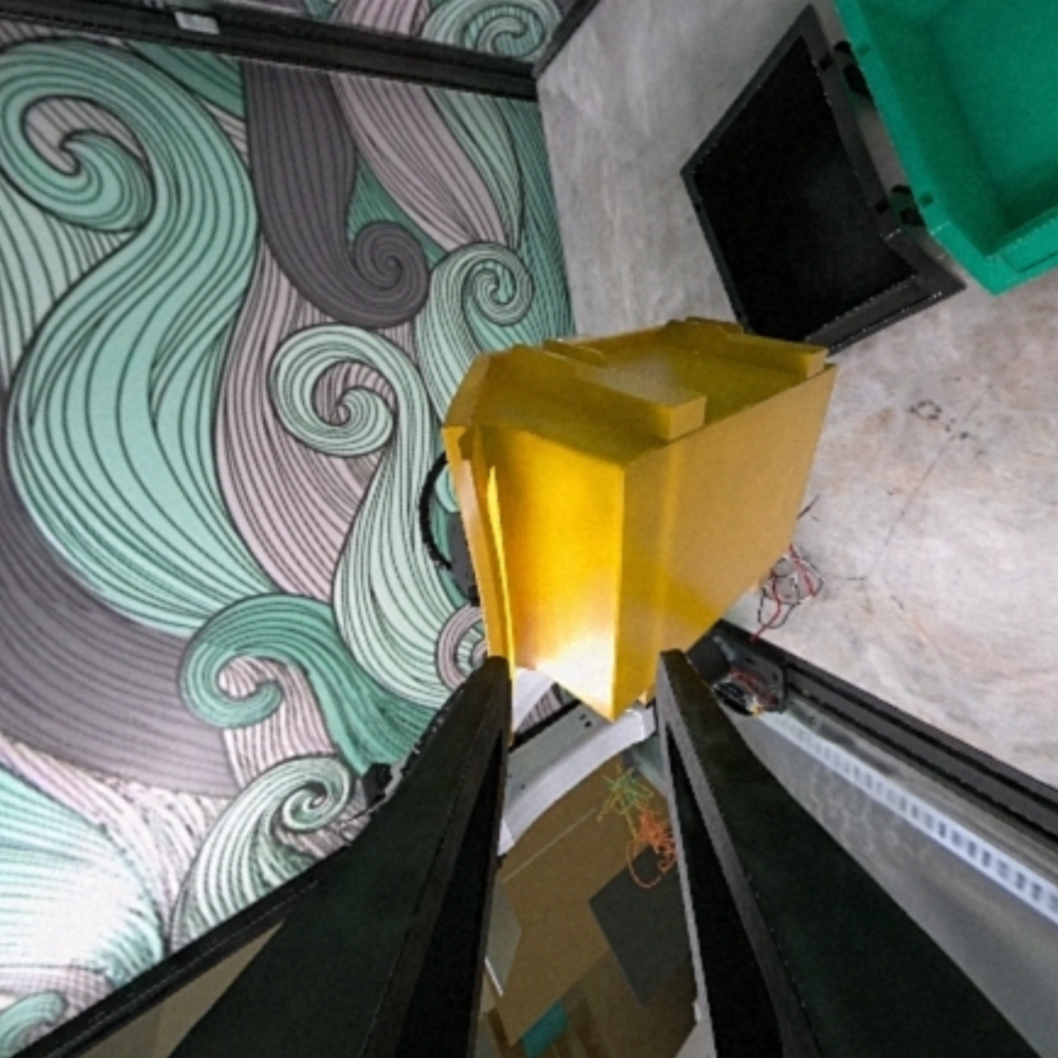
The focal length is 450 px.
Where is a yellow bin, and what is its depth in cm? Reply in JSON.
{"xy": [622, 525], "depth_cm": 11.6}
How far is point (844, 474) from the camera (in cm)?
40.2
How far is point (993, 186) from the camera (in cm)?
26.9
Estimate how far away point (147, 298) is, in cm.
47.2
